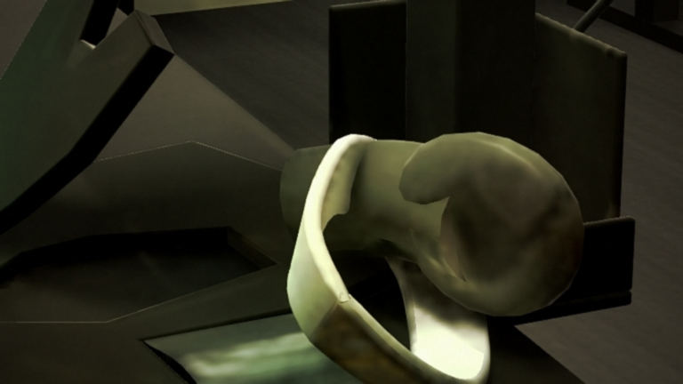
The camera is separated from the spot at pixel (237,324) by 0.460 m.
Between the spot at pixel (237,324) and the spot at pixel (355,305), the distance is 0.079 m.
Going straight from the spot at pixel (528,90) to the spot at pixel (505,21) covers 0.020 m.
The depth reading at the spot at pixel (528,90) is 0.521 m.
